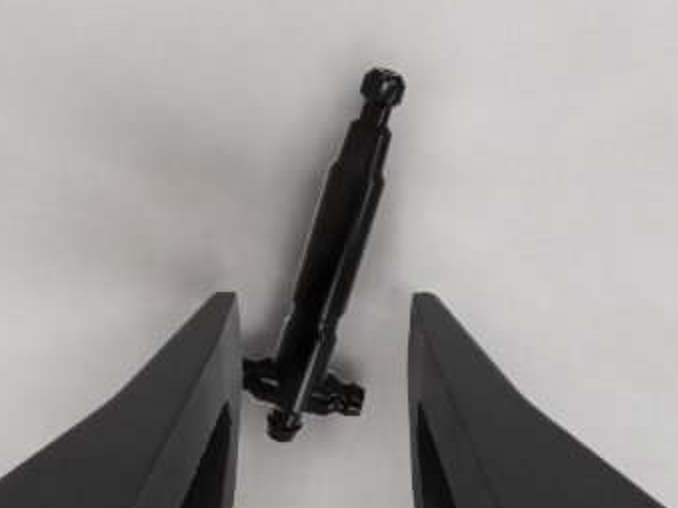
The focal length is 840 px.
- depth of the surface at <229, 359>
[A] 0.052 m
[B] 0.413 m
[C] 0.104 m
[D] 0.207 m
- C
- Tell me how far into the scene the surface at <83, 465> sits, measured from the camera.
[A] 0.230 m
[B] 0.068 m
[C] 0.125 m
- B
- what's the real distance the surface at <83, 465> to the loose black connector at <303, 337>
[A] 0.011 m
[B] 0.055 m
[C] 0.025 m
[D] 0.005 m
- B
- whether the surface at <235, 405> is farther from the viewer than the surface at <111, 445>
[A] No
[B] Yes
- B
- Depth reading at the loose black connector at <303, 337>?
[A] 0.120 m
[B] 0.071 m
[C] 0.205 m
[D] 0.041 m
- A
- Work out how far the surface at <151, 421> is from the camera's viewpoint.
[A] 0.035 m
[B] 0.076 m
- B
